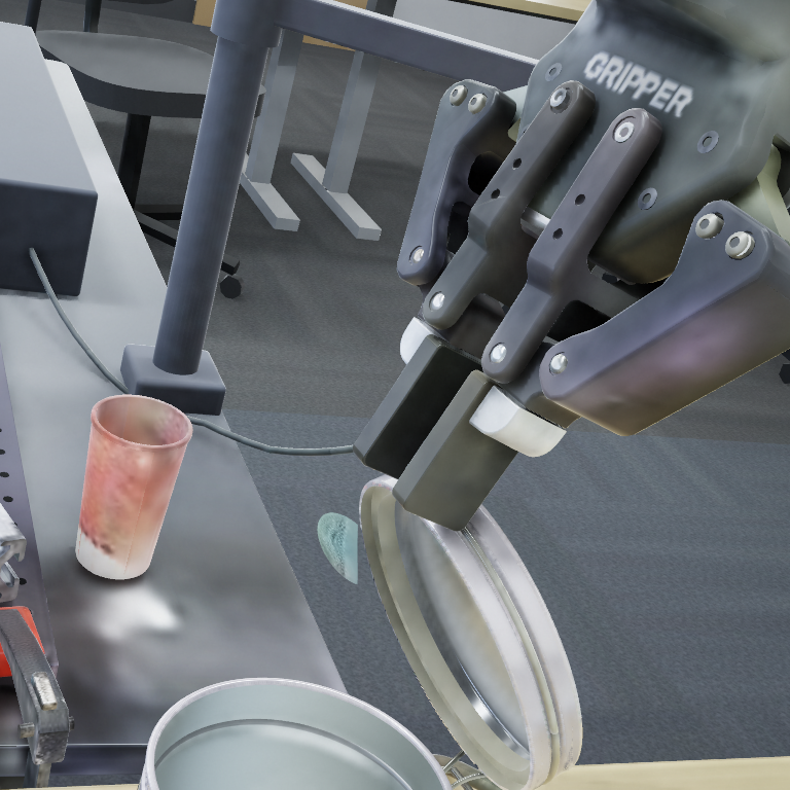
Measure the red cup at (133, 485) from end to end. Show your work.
Actual span ≈ 10.1 cm
Edges: (123, 579), (144, 396)
Span in pixels = √((144 - 123)² + (579 - 396)²) = 184 px
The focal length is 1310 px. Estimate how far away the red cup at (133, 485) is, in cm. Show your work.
Depth = focal length × actual span / span in pixels = 1310 × 10.1 / 184 = 71.9 cm
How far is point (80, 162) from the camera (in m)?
1.051
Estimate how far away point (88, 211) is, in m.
1.002
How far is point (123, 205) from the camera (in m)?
1.247
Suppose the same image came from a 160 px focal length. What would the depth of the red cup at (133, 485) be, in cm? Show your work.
Depth = focal length × actual span / span in pixels = 160 × 10.1 / 184 = 8.8 cm
